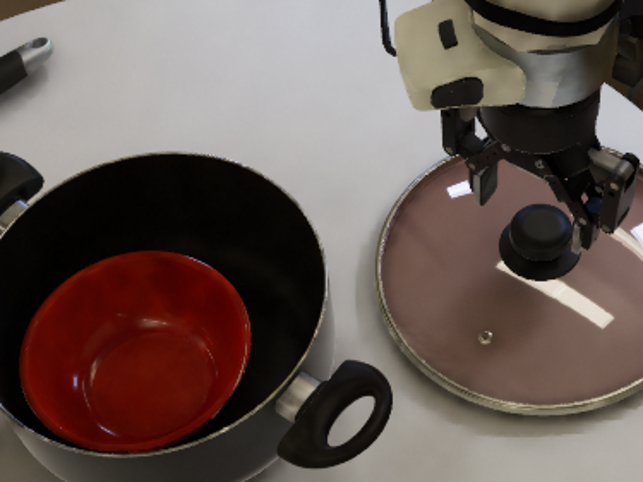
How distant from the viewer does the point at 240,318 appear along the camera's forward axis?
0.949 metres

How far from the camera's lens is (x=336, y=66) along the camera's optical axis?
3.803 feet

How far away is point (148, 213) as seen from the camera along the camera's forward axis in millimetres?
1034

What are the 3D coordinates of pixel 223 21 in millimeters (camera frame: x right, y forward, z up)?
(-86, 1204, 194)

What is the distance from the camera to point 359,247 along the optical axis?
41.19 inches

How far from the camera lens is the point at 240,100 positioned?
3.765 feet

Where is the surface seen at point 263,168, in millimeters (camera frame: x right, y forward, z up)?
(-47, 1102, 58)

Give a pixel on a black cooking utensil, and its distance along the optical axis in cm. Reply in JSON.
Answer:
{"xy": [6, 66], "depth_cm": 116.2}

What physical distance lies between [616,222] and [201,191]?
313 millimetres

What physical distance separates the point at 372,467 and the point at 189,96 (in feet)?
1.262

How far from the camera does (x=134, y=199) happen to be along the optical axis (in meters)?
1.018

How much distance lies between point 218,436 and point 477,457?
19.4 cm

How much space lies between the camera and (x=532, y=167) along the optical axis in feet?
2.914

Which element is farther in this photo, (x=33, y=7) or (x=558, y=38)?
(x=33, y=7)

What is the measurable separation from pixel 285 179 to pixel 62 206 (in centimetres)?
19.1

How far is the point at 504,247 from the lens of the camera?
988 mm

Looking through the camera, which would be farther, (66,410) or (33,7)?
(33,7)

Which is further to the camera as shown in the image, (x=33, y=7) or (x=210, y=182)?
(x=33, y=7)
